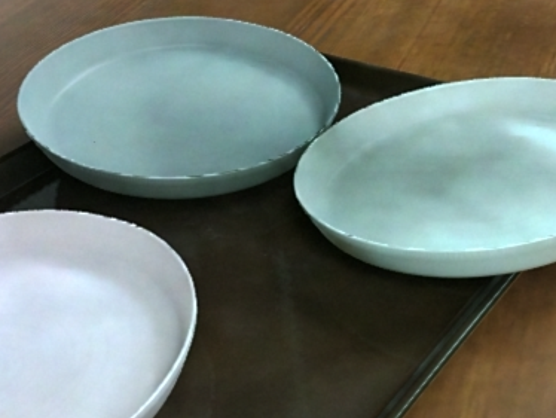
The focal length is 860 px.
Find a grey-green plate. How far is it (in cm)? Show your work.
Pixel: (161, 133)
Opposite edges: (18, 107), (338, 107)
Span in pixels = 338 - 18 = 320 px
Physical span ≈ 18.5 cm
Distance = focal length * physical span / span in pixels = 860 * 18.5 / 320 = 49.7 cm
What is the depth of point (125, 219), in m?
0.45
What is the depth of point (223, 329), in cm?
38.2
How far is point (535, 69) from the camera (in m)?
0.58
